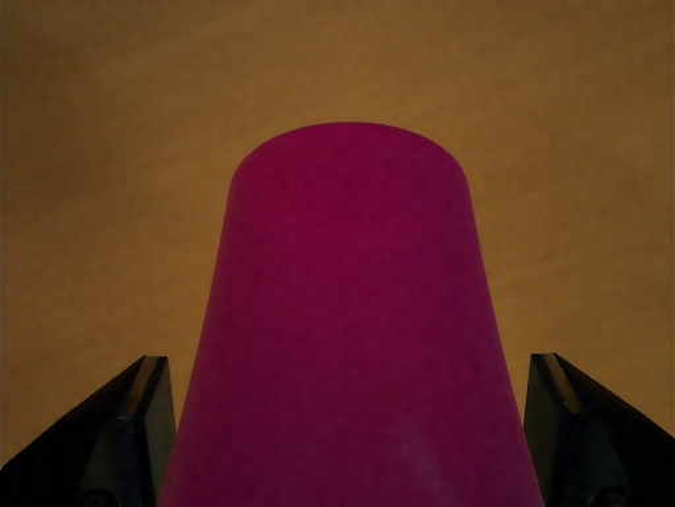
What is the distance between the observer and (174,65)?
0.220 meters

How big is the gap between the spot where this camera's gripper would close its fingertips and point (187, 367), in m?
0.148

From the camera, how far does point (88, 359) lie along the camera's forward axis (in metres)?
0.300

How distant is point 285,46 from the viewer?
21.6cm

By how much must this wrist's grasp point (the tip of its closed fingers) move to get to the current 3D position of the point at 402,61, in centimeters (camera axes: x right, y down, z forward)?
(1.6, -8.4, 4.9)

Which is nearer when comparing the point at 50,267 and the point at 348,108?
the point at 348,108

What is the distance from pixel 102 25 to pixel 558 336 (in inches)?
7.69

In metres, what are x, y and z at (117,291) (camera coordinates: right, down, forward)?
(-0.081, 0.014, 0.277)

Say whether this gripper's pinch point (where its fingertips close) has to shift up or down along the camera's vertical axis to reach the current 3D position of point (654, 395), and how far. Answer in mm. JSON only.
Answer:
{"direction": "down", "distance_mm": 30}

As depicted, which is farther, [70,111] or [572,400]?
[70,111]

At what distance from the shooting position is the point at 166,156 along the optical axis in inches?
9.44

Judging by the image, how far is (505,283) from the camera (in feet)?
0.896

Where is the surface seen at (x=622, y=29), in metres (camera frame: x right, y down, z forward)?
(0.080, -0.063, 0.212)

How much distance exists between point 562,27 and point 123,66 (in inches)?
4.98

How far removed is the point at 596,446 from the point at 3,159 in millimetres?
198

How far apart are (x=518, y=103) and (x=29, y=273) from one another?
0.588 feet

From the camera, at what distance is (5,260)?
26.8cm

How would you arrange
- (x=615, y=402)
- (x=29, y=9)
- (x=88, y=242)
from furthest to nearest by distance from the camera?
(x=88, y=242), (x=29, y=9), (x=615, y=402)

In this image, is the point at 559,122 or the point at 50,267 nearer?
the point at 559,122

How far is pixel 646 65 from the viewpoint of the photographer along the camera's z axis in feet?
0.719

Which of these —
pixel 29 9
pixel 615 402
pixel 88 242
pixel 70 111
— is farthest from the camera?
pixel 88 242

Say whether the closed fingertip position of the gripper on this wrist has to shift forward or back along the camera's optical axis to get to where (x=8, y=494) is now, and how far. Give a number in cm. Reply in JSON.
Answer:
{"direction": "back", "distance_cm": 5.3}

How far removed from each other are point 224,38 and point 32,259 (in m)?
0.112

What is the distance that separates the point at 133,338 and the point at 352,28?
0.150 meters

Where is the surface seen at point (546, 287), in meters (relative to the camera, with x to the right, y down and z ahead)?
(0.076, 0.012, 0.274)

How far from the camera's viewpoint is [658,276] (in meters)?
0.271

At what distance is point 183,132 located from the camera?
0.234 m
